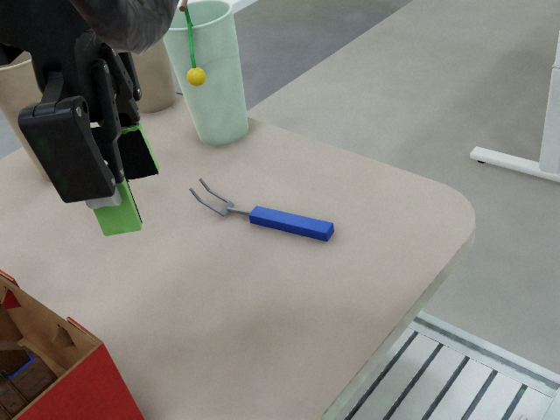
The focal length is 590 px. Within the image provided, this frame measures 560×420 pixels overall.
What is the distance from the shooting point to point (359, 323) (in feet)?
1.58

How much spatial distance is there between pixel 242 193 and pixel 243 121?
12.7 cm

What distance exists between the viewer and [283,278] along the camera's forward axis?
0.54 m

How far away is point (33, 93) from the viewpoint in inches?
25.57

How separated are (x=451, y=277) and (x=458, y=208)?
123.2cm

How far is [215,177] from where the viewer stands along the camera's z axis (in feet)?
2.24

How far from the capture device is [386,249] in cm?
54.5

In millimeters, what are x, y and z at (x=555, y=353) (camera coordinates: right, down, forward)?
(699, 364, 1491)

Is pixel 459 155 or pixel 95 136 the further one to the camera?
pixel 459 155

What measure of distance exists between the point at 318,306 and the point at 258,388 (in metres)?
0.09

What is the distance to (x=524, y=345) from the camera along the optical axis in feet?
5.00

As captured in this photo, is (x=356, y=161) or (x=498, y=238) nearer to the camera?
(x=356, y=161)

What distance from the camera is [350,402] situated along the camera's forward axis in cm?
59.9

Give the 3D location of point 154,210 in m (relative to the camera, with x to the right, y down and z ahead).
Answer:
(-0.139, 0.000, 0.651)

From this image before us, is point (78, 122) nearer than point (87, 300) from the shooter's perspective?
Yes

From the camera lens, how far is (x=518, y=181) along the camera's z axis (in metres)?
2.04

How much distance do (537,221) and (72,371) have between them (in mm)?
1784

